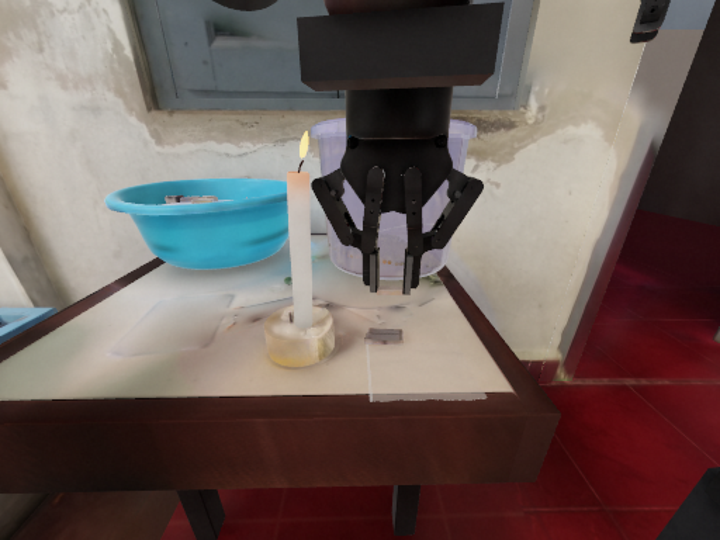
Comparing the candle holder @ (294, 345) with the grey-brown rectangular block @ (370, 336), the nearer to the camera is the candle holder.
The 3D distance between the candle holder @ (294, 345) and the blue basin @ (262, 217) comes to 21.8 centimeters.
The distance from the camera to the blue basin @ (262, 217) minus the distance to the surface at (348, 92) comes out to 17.6 centimeters.
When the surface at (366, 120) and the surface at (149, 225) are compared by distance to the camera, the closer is the surface at (366, 120).
